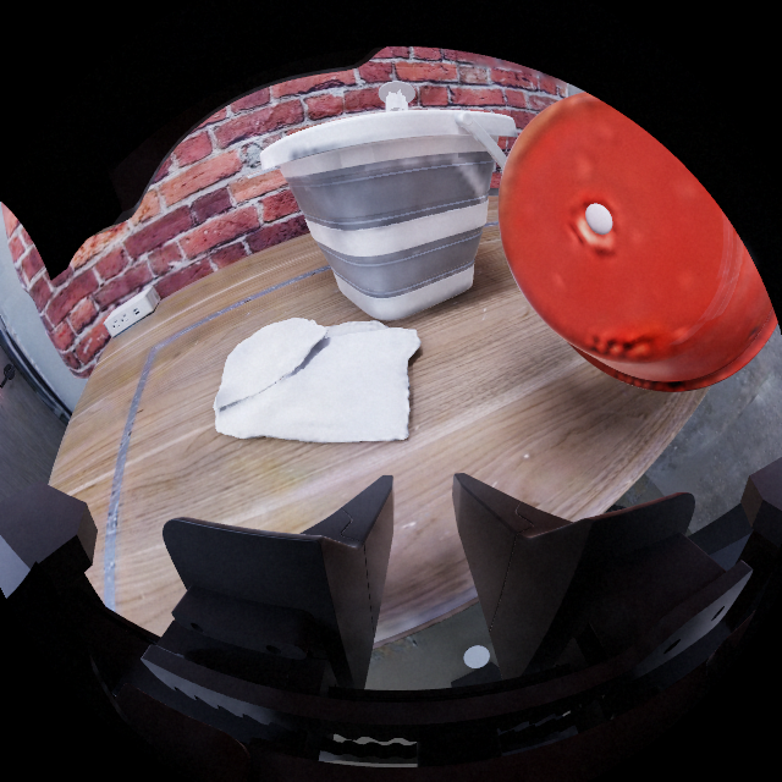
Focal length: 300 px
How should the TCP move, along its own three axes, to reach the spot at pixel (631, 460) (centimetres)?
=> It's 16.2 centimetres right, 2.6 centimetres down and 6.1 centimetres forward.
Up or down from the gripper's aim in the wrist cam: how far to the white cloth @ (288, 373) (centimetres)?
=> The white cloth @ (288, 373) is 2.2 centimetres up.
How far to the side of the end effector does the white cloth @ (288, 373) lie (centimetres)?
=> About 10.8 centimetres left, I think.
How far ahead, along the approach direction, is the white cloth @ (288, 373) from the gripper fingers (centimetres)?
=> 16.0 centimetres along the approach axis.
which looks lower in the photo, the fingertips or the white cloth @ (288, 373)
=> In the photo, the fingertips appear lower than the white cloth @ (288, 373).
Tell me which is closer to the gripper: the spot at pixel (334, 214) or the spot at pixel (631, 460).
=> The answer is the spot at pixel (631, 460).
